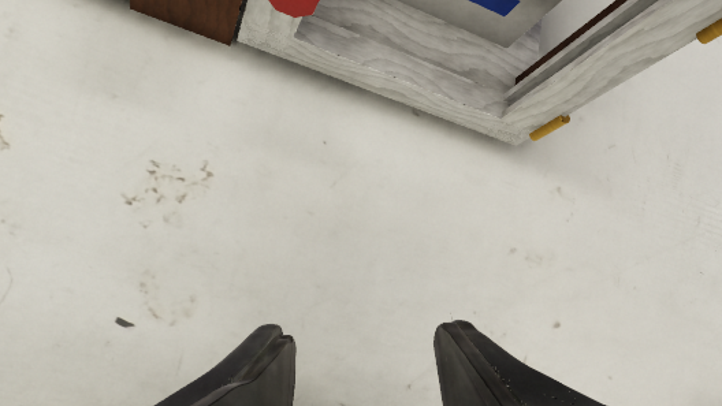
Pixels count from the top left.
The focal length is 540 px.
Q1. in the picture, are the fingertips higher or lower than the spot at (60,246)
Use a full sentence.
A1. The fingertips are lower in the picture.

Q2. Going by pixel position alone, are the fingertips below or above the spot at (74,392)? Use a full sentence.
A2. In the frame, the fingertips are above the spot at (74,392).

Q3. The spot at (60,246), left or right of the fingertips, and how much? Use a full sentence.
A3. The horizontal offset in the image from the tool tip to the spot at (60,246) is 0.11 meters left.

